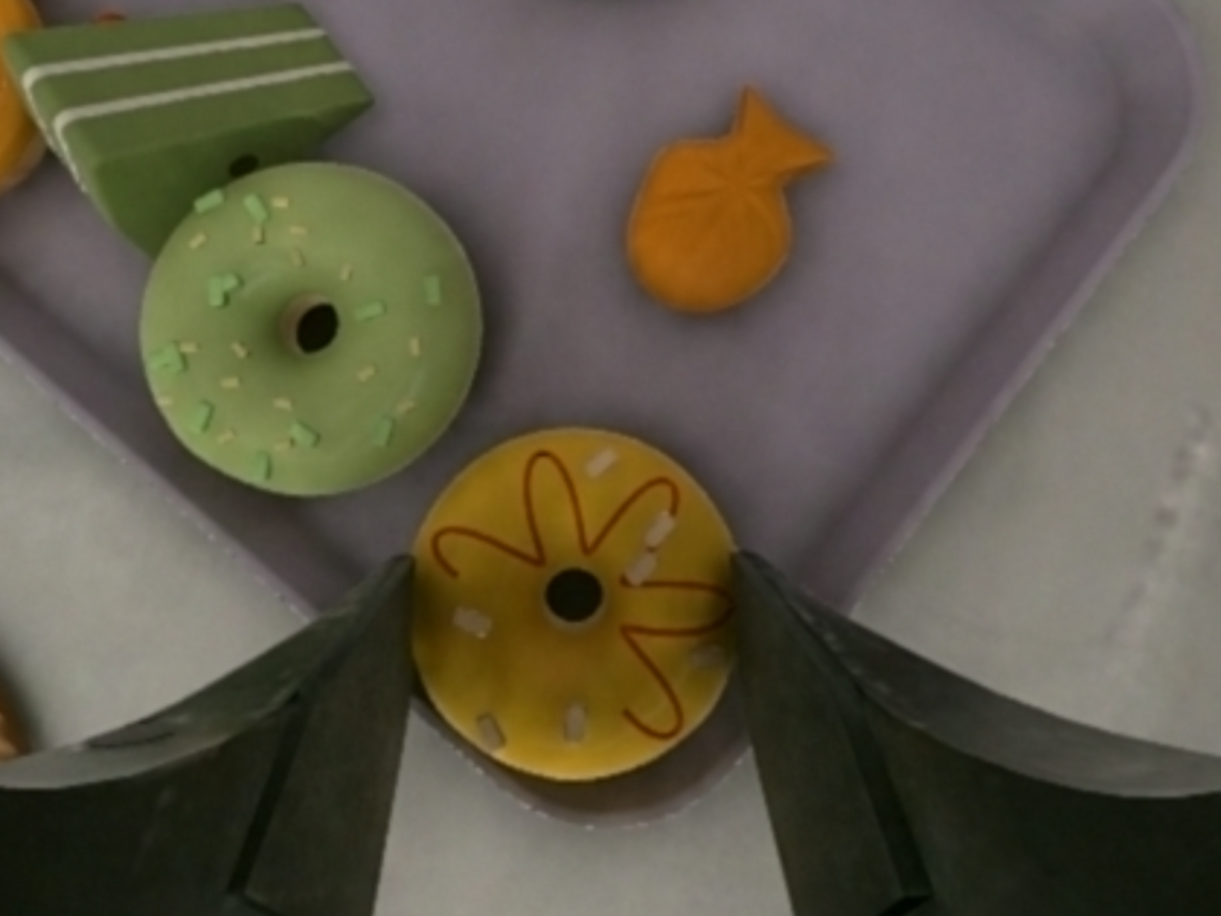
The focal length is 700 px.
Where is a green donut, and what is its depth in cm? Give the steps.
Location: (245, 332)
Endpoints: (160, 253), (461, 404)
Size in pixels = √((461 − 160)² + (404 − 253)²) = 337 px
Physical size ≈ 6.6 cm
Depth = focal length × physical size ÷ size in pixels = 700 × 6.6 ÷ 337 = 13.7 cm
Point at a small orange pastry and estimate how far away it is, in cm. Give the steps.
Location: (690, 236)
Endpoints: (653, 293), (787, 123)
Size in pixels = √((787 − 653)² + (293 − 123)²) = 216 px
Physical size ≈ 5.0 cm
Depth = focal length × physical size ÷ size in pixels = 700 × 5.0 ÷ 216 = 16.2 cm
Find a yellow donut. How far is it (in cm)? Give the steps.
Location: (550, 719)
Endpoints: (574, 427), (574, 779)
Size in pixels = 779 − 427 = 352 px
Physical size ≈ 6.5 cm
Depth = focal length × physical size ÷ size in pixels = 700 × 6.5 ÷ 352 = 12.9 cm
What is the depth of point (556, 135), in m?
0.17
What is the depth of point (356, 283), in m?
0.14
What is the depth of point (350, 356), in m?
0.14
